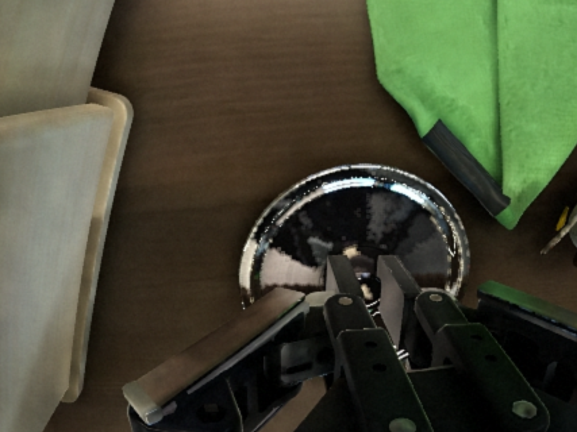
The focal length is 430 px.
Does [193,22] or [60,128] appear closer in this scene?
[60,128]

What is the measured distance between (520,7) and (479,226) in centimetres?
9.4

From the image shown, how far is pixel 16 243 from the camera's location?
9.5cm

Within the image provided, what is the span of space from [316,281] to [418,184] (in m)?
0.056

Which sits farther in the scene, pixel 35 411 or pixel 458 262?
pixel 458 262

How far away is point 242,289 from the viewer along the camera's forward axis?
0.566 feet

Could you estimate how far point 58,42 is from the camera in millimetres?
105

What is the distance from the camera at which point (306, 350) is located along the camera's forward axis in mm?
116

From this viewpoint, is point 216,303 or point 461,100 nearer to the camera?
point 461,100

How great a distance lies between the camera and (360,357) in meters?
0.089

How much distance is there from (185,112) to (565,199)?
17.0 centimetres

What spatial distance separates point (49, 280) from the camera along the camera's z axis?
0.411 ft

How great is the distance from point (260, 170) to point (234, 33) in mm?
53

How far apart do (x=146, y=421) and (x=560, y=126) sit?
172 millimetres

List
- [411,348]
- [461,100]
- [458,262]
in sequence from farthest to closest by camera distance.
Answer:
[458,262]
[461,100]
[411,348]

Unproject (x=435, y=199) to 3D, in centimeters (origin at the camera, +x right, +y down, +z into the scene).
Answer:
(5.8, -0.7, 16.3)

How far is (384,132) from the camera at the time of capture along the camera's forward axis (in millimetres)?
161

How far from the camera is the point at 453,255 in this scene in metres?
0.172

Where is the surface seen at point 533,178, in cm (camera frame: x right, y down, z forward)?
(9.8, -1.5, 15.4)

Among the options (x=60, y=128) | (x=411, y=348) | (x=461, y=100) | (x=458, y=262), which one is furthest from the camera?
(x=458, y=262)

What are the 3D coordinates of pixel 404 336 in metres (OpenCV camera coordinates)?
(0.039, 0.040, 0.136)

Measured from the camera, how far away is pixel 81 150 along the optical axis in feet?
0.406

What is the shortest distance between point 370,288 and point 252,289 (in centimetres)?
4.8
